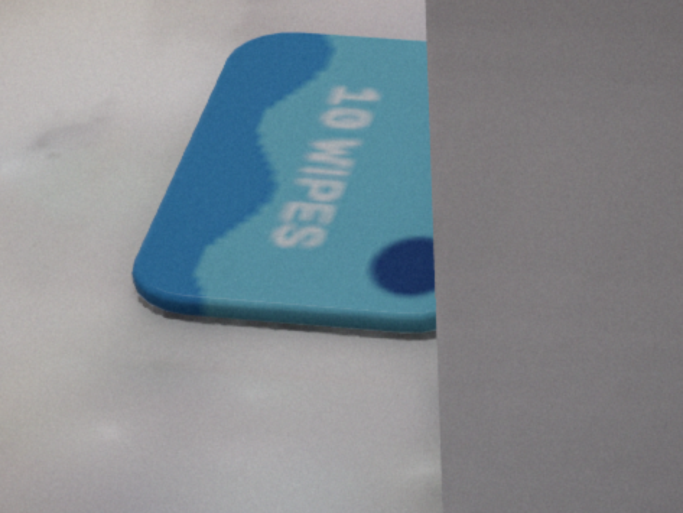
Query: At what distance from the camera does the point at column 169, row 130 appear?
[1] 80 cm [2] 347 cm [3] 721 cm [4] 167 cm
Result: 1
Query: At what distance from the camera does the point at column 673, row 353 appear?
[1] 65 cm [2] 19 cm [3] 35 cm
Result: 1
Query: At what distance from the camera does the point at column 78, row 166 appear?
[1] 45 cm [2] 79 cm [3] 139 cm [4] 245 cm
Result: 2
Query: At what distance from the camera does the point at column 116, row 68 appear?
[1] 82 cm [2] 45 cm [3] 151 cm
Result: 1
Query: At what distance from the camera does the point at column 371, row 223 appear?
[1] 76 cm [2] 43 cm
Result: 1
